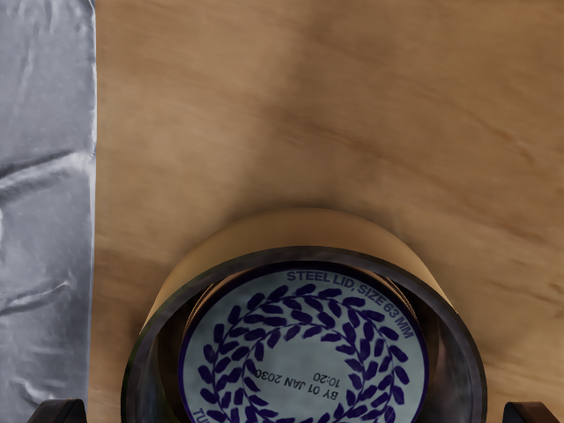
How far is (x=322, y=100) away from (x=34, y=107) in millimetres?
69

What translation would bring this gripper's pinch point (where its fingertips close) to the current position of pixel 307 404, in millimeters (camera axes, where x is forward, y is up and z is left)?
(13, -8, -4)

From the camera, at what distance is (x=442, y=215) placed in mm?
122

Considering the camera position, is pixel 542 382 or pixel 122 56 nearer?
pixel 122 56

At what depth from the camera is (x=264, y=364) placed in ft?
0.405

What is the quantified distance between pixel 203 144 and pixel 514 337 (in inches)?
3.82

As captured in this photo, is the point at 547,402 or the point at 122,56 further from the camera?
the point at 547,402

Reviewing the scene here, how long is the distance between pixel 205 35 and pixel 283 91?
0.022 metres

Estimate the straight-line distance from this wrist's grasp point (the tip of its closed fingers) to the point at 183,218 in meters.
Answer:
0.050

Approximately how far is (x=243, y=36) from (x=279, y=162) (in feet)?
0.099

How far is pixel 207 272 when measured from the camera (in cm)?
10.0

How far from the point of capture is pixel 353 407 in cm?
12.7

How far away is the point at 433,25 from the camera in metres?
0.110

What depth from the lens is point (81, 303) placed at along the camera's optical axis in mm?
128

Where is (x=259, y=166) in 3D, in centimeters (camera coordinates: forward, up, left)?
(11.9, 1.1, 0.6)

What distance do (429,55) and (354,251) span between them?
50 millimetres

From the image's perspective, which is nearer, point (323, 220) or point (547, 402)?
point (323, 220)

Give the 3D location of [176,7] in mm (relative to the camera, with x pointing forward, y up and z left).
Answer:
(109, 46, 24)

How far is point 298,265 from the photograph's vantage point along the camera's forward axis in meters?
0.116

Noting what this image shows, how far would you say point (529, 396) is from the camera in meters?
0.135

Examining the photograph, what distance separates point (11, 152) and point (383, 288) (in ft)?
0.317

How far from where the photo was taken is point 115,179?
0.120m

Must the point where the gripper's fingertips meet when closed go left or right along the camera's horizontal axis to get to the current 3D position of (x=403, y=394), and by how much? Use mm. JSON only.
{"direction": "right", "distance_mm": 29}

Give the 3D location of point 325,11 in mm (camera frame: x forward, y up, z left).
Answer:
(109, 45, -10)
